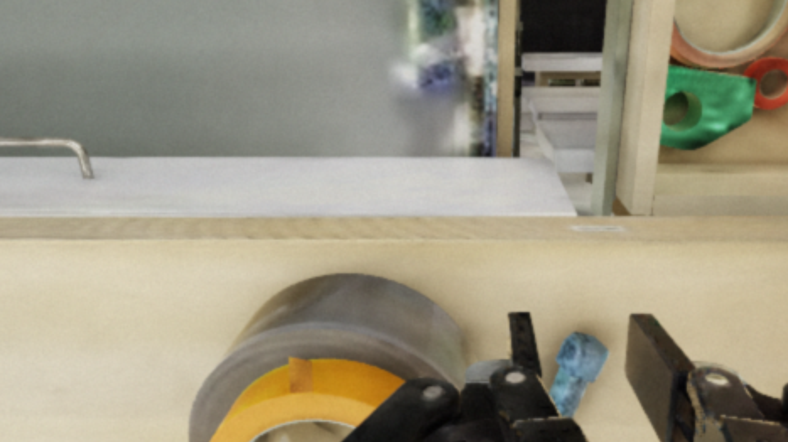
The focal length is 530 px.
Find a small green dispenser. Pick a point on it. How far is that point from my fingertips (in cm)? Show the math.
Where the fingertips would meet: at (576, 341), depth ~ 16.7 cm
Small green dispenser: at (729, 97), depth ~ 35.0 cm
Forward = object depth - fingertip depth = 35.0 - 16.7 = 18.3 cm
Right of the fingertips ~ 13.8 cm
Down from the fingertips ~ -11.9 cm
Total distance = sqrt(forward**2 + right**2 + down**2) = sqrt(18.3**2 + 13.8**2 + (-11.9)**2) = 25.8 cm
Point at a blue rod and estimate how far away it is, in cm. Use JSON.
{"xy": [567, 388], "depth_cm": 26.1}
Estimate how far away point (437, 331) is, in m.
0.246
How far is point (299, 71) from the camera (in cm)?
45.9
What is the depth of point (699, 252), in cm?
25.4
